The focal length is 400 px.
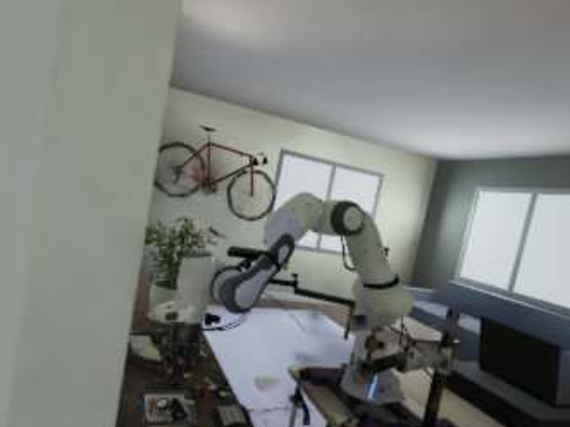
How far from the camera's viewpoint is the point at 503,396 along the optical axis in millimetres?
1484

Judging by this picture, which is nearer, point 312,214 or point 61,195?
point 61,195

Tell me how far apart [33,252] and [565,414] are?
5.826ft

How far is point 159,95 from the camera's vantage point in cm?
49.8

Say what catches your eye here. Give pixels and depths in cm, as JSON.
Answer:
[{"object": "square tray", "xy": [143, 402], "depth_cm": 98.1}, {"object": "potted plant", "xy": [167, 291], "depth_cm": 163.1}]

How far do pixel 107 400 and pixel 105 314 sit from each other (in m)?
0.119

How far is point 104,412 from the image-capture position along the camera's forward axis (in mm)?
498

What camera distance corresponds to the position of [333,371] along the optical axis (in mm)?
1508

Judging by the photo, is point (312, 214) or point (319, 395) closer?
point (312, 214)

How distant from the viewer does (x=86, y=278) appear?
480mm

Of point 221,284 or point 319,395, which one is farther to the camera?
point 319,395

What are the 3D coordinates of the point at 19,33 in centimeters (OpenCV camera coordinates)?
(-29.4, -19.6, 44.3)

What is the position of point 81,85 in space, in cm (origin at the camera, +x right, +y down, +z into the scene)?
(-23.7, -14.7, 46.5)

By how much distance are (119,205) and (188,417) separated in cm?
70.2

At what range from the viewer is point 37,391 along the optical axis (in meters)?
0.466

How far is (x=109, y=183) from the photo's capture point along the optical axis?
48.3cm

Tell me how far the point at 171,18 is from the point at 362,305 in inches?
42.14

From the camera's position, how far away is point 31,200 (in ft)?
1.497
